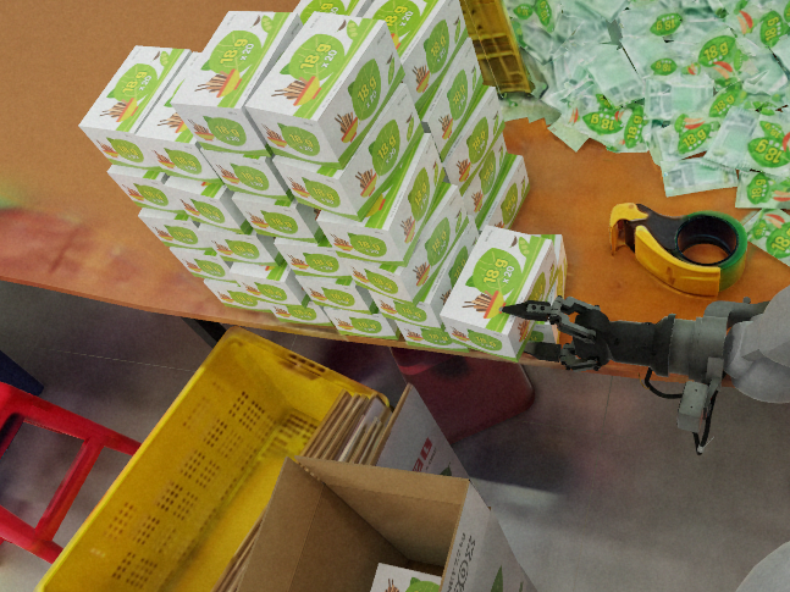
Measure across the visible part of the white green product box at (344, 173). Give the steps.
Physical span ≈ 16.4 cm
Endpoints: (297, 201), (422, 128)
Span in pixels = √((422 - 297)² + (201 - 128)²) = 145 px
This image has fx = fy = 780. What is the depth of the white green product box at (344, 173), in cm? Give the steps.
Distance from the camera = focal length · physical span / span in pixels = 780 · 16.4 / 145 = 88.2 cm
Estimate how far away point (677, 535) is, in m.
1.526
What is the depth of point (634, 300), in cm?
105.0
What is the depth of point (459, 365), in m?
1.537
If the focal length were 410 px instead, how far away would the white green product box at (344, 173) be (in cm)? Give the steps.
Distance from the camera = focal length · physical span / span in pixels = 410 · 16.4 / 145 = 46.4 cm
